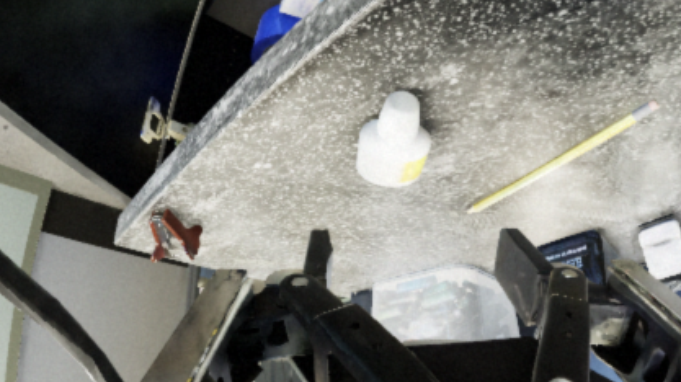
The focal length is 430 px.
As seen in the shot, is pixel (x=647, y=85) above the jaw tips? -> Yes
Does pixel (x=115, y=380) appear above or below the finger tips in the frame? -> Below
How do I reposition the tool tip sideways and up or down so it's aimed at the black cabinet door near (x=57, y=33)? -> Left by 297 millimetres, up by 115 millimetres
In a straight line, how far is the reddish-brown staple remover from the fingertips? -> 265 millimetres
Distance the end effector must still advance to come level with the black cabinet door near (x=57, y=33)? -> 208 millimetres
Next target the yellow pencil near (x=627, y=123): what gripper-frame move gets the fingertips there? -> Right by 155 millimetres, up by 43 millimetres, forward by 82 millimetres
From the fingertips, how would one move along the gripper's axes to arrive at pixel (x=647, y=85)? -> Right by 155 millimetres, up by 70 millimetres, forward by 65 millimetres
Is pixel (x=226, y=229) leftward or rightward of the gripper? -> Left
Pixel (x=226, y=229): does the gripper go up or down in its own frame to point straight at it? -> Down
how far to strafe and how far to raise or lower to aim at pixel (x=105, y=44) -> Left by 283 millimetres, up by 99 millimetres
